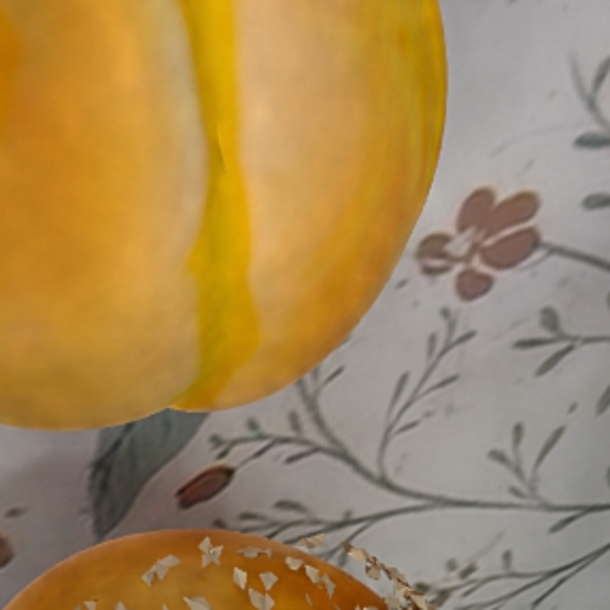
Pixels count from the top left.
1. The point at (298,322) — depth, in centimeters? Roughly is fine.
around 12cm
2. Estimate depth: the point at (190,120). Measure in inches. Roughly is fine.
around 4in
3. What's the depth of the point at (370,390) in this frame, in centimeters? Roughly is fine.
around 22cm
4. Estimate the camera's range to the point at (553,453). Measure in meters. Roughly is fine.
around 0.25m
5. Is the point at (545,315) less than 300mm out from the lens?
yes
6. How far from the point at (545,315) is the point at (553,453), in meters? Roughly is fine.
around 0.03m
